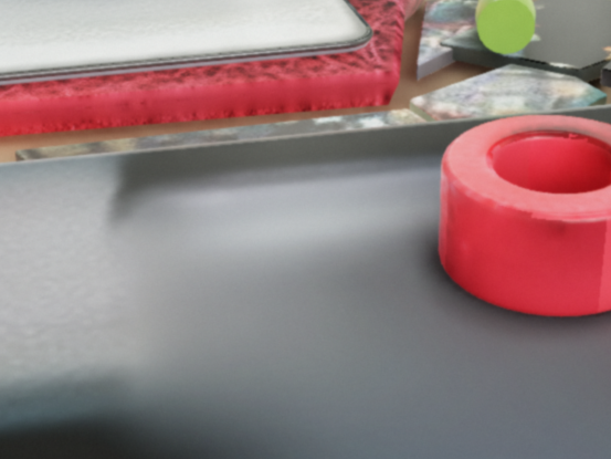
Is the surface at (271, 61) nearer to the point the photo was taken from than the red tape roll @ (530, 188)?

No.

The surface at (223, 237) — depth? Tell me briefly.

20.1cm or so.

What's the z-distance of the surface at (93, 420) from the camera? Tell me briefly.

16.5cm from the camera.

Depth reading at the surface at (365, 66)? Tell me briefly.

Somewhere near 31.1cm.

how far away is the surface at (93, 420) from the red tape roll @ (530, 188)
Tell me briefly.

7.2cm

the depth at the surface at (425, 421)? Tell me briefly.

Its depth is about 16.3cm.

